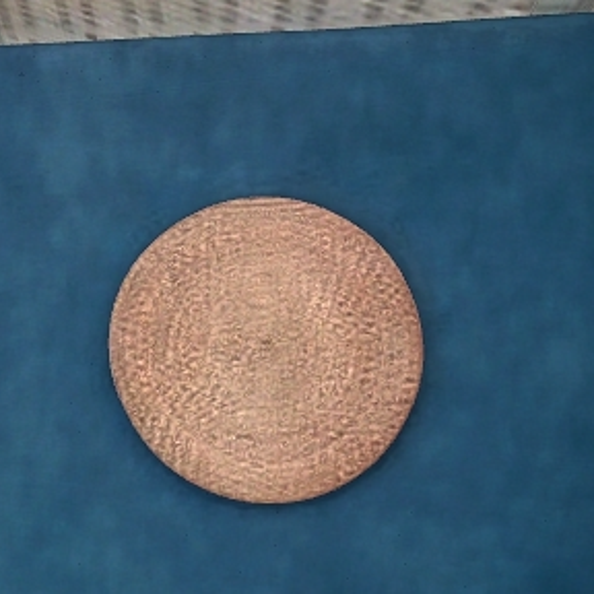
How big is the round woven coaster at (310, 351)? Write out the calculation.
Physical size ≈ 15.4 cm
Edge pixels: (109, 350), (422, 350)
Size in the image = 422 − 109 = 313 px
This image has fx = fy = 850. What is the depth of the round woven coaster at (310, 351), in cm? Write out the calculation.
Depth = focal length × physical size / size in the image = 850 × 15.4 / 313 = 41.8 cm
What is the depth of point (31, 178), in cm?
46.1
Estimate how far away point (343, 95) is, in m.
0.47
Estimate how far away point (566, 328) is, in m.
0.42
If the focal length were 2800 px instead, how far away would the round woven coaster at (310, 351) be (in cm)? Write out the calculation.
Depth = focal length × physical size / size in the image = 2800 × 15.4 / 313 = 137.8 cm
